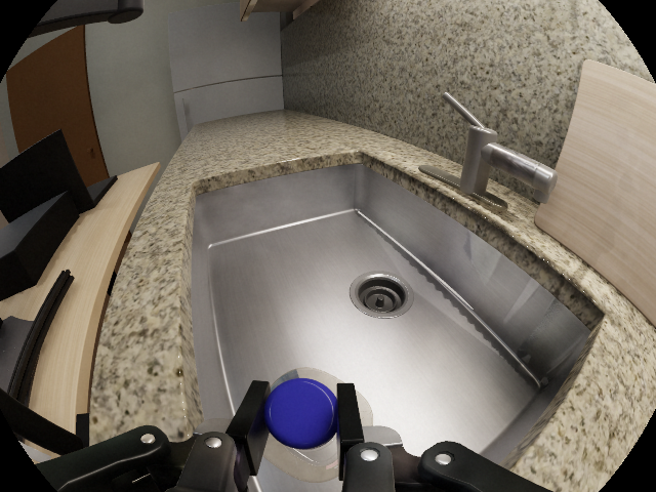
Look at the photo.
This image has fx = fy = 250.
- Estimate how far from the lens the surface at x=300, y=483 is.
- 188 mm
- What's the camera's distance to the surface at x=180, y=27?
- 974 mm
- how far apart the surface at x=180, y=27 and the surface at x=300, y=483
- 2045 mm
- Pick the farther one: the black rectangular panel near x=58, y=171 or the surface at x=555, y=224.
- the black rectangular panel near x=58, y=171
